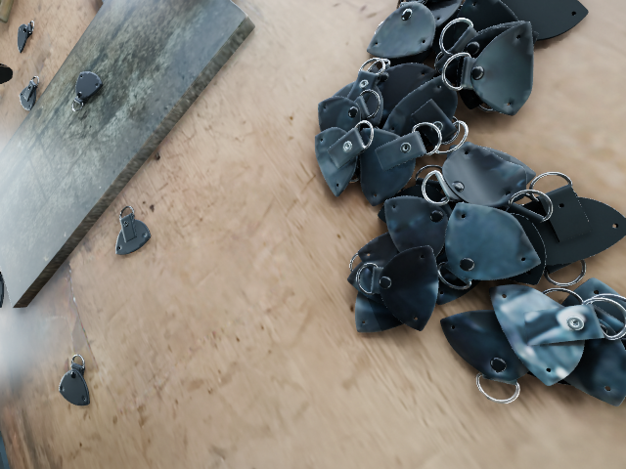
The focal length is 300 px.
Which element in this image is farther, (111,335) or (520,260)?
(111,335)

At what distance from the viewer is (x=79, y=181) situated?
0.351 meters

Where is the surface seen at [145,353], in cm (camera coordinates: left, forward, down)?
(16.4, 29.4, 11.6)

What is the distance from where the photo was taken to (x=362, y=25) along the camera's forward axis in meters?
0.250

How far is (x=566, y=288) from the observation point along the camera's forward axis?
174 millimetres

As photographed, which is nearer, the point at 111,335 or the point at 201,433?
the point at 201,433

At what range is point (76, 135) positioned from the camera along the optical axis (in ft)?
1.200

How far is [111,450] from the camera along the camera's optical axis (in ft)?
0.967

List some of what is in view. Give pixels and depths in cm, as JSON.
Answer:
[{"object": "riveted leather fob", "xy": [90, 80], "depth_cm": 36.5}]

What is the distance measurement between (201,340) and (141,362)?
0.256ft

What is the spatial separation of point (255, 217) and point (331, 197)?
71mm

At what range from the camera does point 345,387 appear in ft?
0.707

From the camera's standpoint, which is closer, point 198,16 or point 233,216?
point 233,216

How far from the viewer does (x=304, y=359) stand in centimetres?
23.0

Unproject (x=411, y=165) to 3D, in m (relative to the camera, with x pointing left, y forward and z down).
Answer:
(-0.066, 0.203, -0.046)

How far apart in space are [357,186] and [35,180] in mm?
423

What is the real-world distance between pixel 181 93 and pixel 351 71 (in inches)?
6.82

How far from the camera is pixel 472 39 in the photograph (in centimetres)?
19.1
